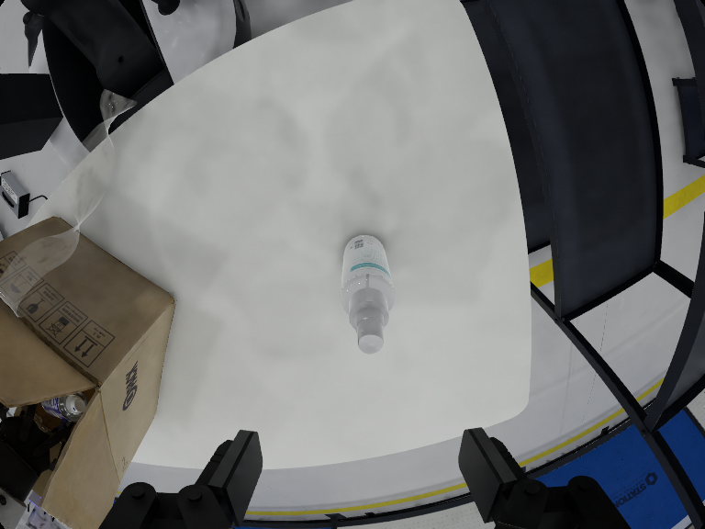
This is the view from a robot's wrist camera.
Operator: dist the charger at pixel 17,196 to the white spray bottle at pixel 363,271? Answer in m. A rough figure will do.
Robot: About 1.68 metres.
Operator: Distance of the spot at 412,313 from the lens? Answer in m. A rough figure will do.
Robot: Somewhere near 0.32 metres.
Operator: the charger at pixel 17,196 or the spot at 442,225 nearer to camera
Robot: The spot at 442,225 sits closer.
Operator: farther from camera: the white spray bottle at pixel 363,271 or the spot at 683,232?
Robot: It would be the spot at 683,232.
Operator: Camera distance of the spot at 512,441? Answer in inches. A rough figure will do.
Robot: 56 inches, roughly.
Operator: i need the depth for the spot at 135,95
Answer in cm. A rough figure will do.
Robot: The depth is 52 centimetres.
